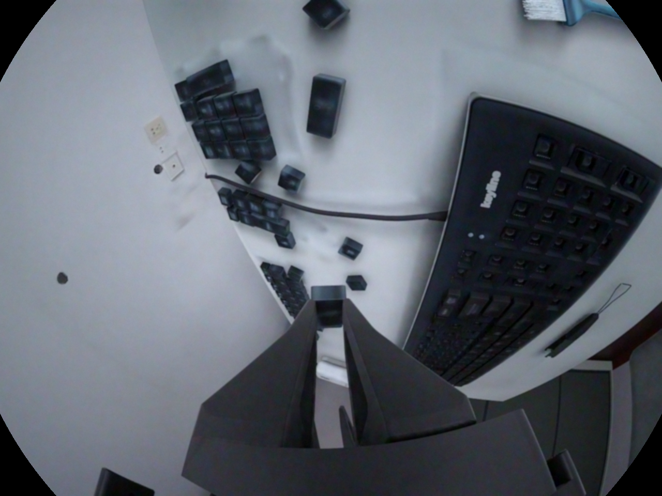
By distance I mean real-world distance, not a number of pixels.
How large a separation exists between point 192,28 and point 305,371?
197 millimetres

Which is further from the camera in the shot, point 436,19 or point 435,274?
point 435,274

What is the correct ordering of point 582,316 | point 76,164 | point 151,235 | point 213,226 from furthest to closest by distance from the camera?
point 213,226
point 151,235
point 76,164
point 582,316

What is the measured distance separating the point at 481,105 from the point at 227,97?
13.9 cm

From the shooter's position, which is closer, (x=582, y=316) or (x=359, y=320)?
(x=359, y=320)

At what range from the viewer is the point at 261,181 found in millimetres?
190

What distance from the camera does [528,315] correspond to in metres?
0.160

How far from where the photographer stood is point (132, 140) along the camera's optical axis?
672mm

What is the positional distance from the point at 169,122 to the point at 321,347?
1.004 meters

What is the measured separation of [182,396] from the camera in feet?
3.374

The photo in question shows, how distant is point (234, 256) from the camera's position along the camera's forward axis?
1.358m

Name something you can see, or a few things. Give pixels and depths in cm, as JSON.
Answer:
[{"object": "black keyboard", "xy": [543, 232], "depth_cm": 11.1}, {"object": "black keycap", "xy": [321, 11], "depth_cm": 8.0}]

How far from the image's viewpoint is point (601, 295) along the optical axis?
13.6 centimetres

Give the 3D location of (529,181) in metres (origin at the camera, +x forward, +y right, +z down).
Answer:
(0.099, 0.101, -0.034)

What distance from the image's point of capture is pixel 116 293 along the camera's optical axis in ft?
2.314

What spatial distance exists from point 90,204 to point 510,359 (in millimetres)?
1134

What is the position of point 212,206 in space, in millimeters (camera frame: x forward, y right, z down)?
(1141, -578, -203)

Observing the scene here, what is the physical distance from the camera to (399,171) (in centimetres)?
14.4
